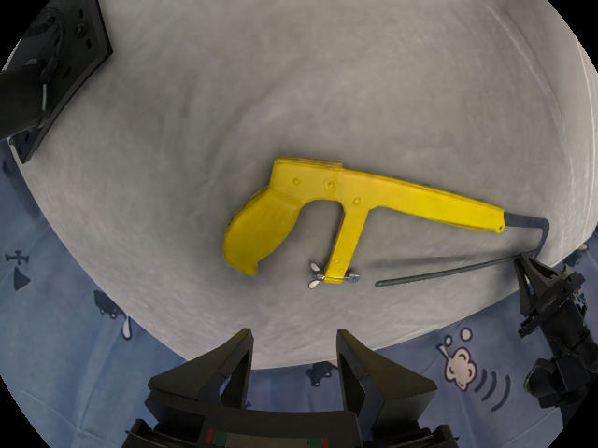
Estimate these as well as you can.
offset from gripper axis to the surface at [92, 381] - 12.2 in left, then 6.9 in down
L/R of the grey saw blade w.r.t. gripper - right
tool tip to the surface at [67, 320] - 13.5 in
left or right from the fingertips to the surface at [542, 185] - right
the surface at [542, 185] up/down offset (gripper frame) - 4.2 in up
